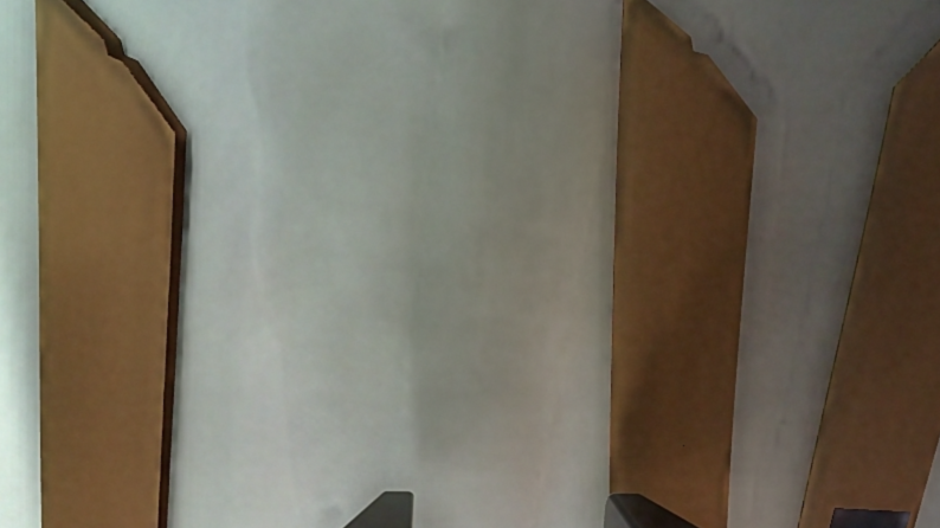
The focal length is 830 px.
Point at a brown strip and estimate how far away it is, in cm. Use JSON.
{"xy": [665, 302], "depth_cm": 11.1}
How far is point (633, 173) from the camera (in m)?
0.106
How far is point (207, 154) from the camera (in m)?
0.108
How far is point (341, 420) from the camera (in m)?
0.120
